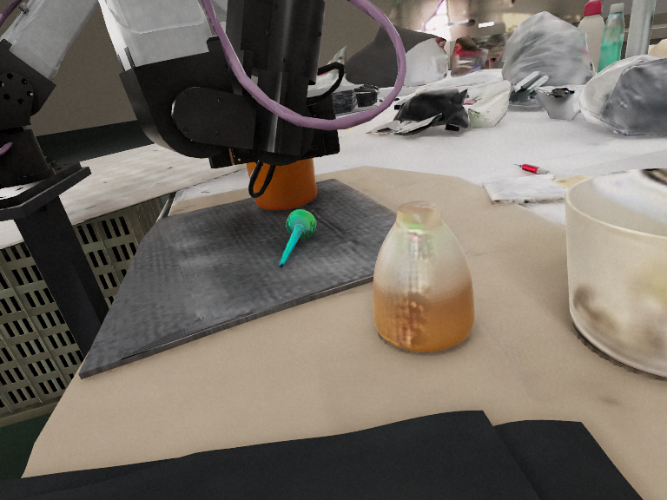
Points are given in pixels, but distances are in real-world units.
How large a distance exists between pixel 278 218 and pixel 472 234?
239mm

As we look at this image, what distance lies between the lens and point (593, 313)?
223mm

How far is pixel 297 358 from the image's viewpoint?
0.266m

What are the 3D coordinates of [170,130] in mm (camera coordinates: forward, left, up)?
(259, 106, 78)

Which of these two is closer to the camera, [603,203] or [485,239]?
[603,203]

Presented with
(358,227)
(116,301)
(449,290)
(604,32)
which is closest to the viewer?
(449,290)

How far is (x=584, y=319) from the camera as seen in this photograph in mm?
234

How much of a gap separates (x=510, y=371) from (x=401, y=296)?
0.247 ft

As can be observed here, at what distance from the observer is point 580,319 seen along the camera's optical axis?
0.238 m

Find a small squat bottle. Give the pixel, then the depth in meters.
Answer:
(412, 266), 0.235 meters

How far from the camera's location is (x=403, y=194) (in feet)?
1.775

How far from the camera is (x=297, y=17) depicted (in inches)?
11.39

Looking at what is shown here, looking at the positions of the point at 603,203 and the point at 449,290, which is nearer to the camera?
the point at 449,290

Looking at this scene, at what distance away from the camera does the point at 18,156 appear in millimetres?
471

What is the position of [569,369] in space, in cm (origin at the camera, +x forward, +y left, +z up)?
(22.6, -13.4, -6.8)

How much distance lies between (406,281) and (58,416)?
0.762ft

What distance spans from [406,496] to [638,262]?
151 millimetres

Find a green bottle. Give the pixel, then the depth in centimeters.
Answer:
(614, 46), 115.0 centimeters

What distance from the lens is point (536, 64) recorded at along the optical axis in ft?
3.474

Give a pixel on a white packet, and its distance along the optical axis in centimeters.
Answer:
(533, 185), 49.0 centimeters
